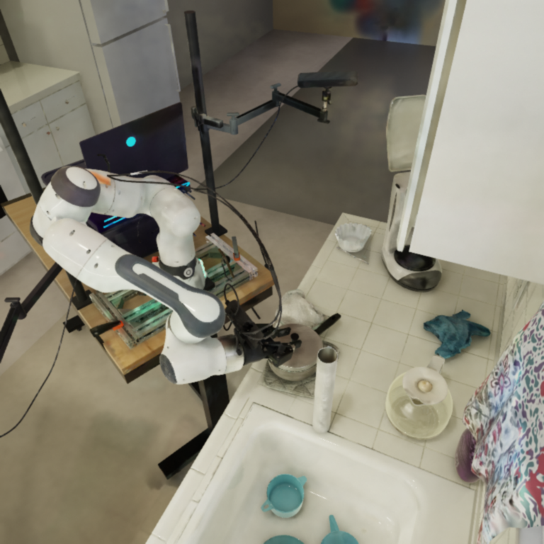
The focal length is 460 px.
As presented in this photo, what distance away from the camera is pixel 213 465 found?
3.606 ft

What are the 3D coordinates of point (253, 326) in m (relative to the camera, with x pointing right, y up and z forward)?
(-0.042, -0.125, 1.074)

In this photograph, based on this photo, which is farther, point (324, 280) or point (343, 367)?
point (324, 280)

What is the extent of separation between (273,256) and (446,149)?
232.3 centimetres

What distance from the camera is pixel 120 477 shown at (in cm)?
200.2

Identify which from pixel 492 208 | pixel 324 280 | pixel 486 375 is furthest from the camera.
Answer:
pixel 324 280

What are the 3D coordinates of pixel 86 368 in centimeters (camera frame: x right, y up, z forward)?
(-97.3, -50.6, 243.1)

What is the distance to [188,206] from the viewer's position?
4.139 ft

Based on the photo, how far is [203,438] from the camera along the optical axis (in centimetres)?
205.0

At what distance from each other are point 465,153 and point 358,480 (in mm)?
822

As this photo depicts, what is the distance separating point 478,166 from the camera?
756 millimetres

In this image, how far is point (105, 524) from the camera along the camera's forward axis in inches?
73.38

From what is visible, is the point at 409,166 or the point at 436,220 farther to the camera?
the point at 409,166

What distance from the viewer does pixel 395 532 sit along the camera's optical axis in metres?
1.141

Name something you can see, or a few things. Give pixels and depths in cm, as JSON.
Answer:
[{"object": "teal container", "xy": [291, 491], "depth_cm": 123.3}, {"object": "glass coffee carafe", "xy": [428, 406], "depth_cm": 105.4}, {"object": "pot", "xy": [279, 372], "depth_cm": 124.5}, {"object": "tube", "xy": [324, 400], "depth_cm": 105.4}, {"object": "white paper filter", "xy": [349, 236], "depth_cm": 172.7}, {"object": "blue cloth", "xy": [454, 336], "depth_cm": 132.8}]

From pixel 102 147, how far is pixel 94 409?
1.364 metres

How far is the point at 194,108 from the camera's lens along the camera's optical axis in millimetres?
1508

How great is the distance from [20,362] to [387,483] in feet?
6.931
